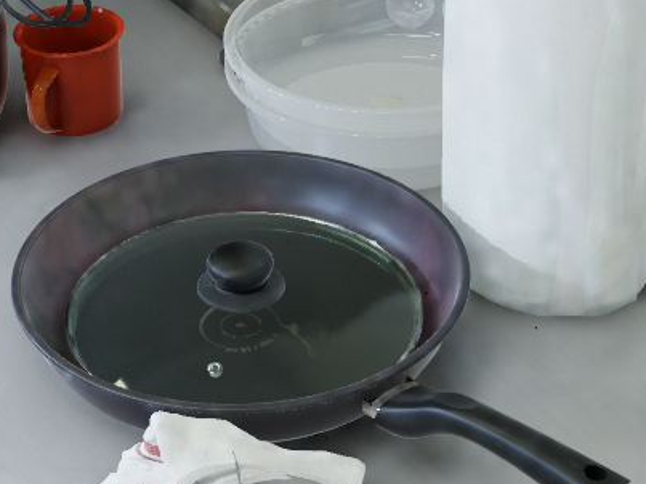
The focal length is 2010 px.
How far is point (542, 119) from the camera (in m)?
1.323
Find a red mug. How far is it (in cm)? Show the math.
Pixel: (90, 53)
Endpoints: (24, 83), (120, 64)
Apparent size = √((120 - 24)² + (83 - 64)²) = 98 px
Actual size ≈ 8.0 cm
Depth = focal length · actual size / apparent size = 2010 · 8.0 / 98 = 164.1 cm
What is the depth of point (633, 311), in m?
1.400
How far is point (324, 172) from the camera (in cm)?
149.0
